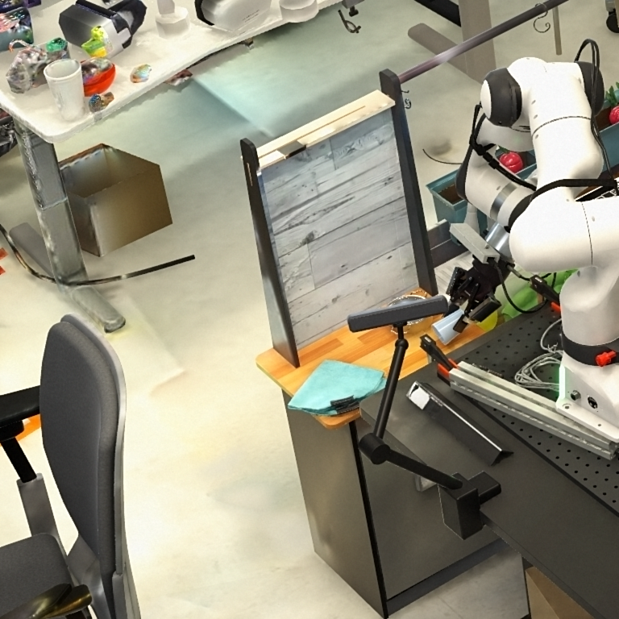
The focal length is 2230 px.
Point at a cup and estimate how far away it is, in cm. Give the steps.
Position in the image: (71, 99)
Edge pixels: (58, 59), (81, 116)
Size in pixels = √((81 − 58)² + (116 − 59)²) = 61 px
True size ≈ 14.4 cm
Distance from the camera = focal length × true size ÷ size in pixels = 2230 × 14.4 ÷ 61 = 526.4 cm
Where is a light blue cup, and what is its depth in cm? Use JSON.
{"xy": [443, 334], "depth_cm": 439.8}
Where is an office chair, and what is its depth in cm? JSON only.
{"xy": [76, 366], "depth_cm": 391.5}
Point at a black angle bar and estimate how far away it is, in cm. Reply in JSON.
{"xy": [458, 417], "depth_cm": 399.5}
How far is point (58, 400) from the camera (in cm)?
402.5
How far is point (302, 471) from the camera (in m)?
4.695
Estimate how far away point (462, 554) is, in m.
4.697
